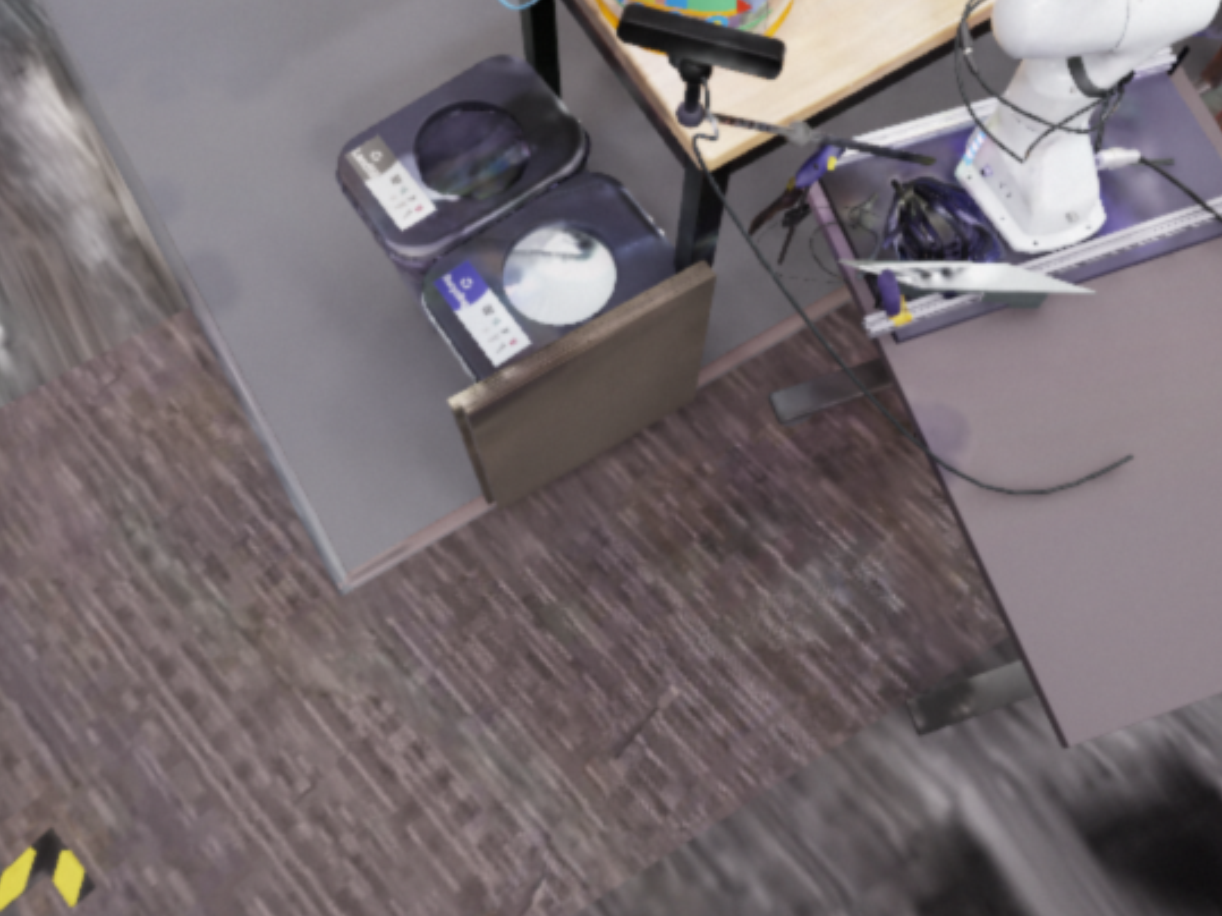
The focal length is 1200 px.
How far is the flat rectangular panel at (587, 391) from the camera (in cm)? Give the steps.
Real size ≈ 49.0 cm
Opposite edges: (469, 457), (707, 326)
Apparent size = √((707 - 469)² + (457 - 326)²) = 272 px
Depth = focal length × real size / apparent size = 1200 × 49.0 / 272 = 216.2 cm
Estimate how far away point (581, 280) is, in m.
2.115
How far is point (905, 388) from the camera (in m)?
1.627
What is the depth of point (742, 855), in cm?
220.4
